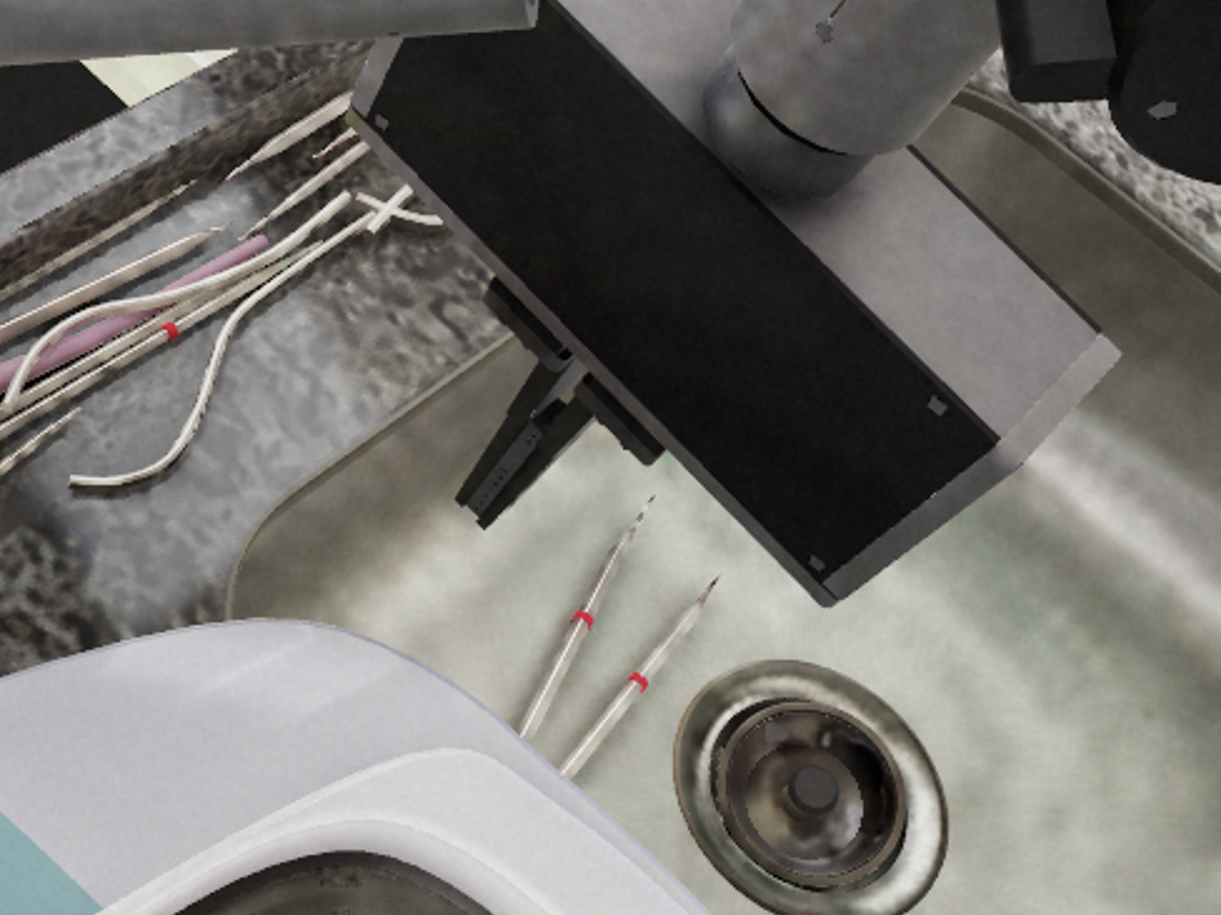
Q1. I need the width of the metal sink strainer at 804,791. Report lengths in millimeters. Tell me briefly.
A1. Close to 64 mm.

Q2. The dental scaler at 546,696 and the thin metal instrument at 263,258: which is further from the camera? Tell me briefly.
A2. The dental scaler is further away.

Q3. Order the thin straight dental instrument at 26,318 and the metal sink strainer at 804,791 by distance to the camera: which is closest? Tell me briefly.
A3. Going with the thin straight dental instrument.

